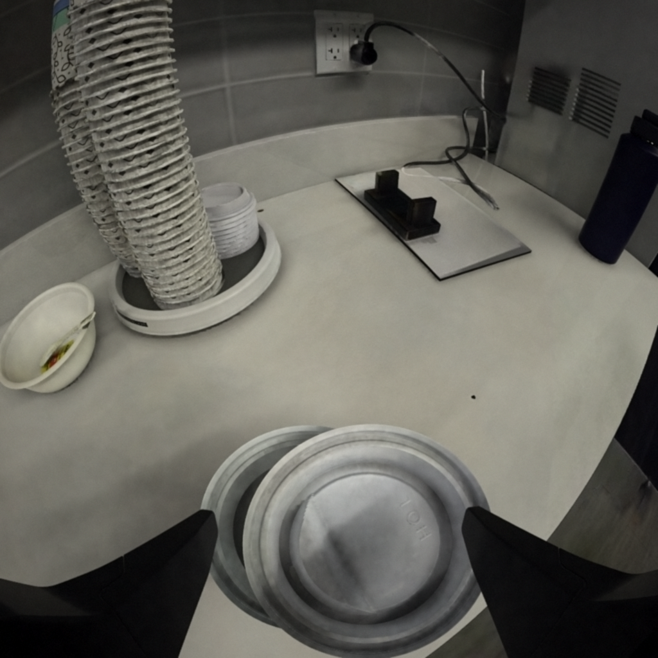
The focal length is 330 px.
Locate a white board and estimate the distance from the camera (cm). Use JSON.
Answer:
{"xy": [461, 247], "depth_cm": 42.8}

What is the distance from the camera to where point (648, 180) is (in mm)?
299

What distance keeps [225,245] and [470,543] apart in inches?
14.84

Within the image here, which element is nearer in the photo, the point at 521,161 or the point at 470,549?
the point at 470,549

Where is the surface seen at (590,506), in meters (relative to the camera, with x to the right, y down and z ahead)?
(1.033, 0.700, 0.870)

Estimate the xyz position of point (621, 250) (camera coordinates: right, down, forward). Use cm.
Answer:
(52.1, -13.9, 40.9)

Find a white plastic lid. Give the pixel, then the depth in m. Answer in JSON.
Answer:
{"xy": [396, 561], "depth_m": 0.103}

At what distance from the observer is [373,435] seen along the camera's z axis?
128mm

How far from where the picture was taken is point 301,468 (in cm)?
11.8

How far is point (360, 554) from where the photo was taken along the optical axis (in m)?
0.106

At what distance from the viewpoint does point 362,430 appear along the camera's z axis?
126 millimetres

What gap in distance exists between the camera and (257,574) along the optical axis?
9.2 centimetres

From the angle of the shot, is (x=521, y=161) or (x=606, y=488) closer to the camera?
(x=521, y=161)

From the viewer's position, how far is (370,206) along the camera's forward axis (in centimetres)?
49.3

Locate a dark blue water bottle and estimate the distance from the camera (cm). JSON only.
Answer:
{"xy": [626, 187], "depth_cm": 33.4}

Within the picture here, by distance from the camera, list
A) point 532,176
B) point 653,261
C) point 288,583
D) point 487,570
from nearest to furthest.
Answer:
1. point 487,570
2. point 288,583
3. point 653,261
4. point 532,176

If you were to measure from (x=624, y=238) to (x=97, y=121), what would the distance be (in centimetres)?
72.5

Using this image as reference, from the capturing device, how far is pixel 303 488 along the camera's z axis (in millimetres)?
126

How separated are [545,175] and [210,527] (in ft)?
2.801

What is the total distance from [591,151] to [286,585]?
825 millimetres
